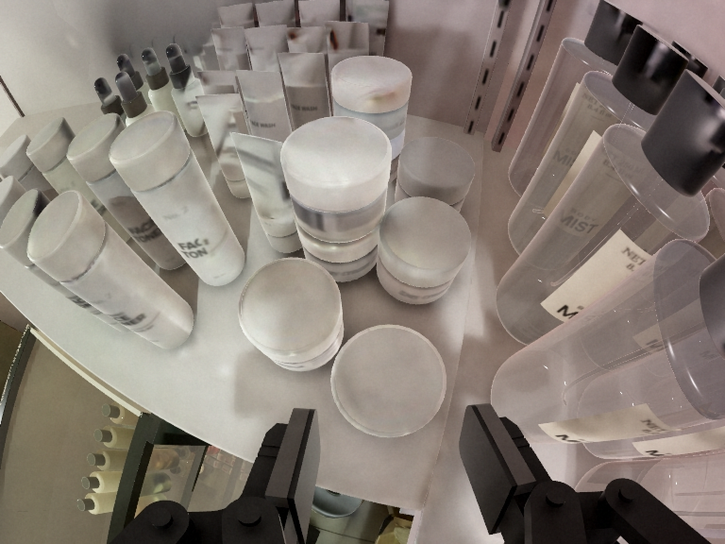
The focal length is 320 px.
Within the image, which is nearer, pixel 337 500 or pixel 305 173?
pixel 305 173

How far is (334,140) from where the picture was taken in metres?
0.127

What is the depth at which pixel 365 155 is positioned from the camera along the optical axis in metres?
0.122

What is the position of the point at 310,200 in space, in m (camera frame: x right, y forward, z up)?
(-0.021, 0.124, 0.028)

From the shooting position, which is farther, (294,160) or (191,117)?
(191,117)

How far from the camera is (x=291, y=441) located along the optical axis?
75 mm

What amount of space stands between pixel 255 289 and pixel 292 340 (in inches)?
1.17

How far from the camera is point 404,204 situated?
162 mm

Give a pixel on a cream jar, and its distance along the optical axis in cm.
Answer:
(383, 388), 11.9 cm

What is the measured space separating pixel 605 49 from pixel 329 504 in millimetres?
1397

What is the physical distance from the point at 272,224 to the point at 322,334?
73mm

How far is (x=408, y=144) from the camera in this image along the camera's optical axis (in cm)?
18.5

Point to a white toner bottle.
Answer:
(219, 258)

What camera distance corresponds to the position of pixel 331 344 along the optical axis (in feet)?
0.479

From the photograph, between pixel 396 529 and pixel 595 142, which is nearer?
pixel 595 142

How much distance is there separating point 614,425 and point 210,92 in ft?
0.853

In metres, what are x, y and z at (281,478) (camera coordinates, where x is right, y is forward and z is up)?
(-0.018, 0.062, -0.047)

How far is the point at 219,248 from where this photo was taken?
0.157m

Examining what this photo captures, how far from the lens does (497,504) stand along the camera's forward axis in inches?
2.40
